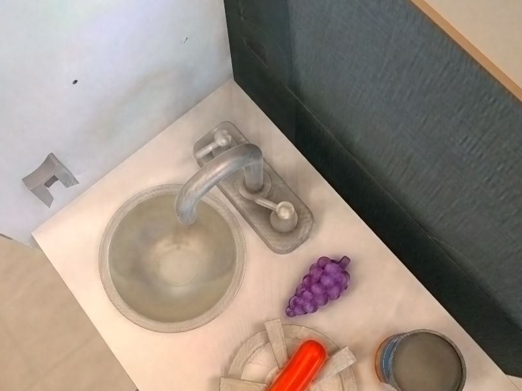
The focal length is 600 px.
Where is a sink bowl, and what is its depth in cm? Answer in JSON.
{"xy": [188, 274], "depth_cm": 70.1}
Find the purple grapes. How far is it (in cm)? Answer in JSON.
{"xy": [331, 277], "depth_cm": 59.3}
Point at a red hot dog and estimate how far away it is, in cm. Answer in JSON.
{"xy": [314, 355], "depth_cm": 56.2}
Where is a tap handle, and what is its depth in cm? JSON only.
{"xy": [286, 222], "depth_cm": 60.6}
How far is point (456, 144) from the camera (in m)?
0.461
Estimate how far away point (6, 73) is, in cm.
43.0
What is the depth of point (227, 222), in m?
0.655
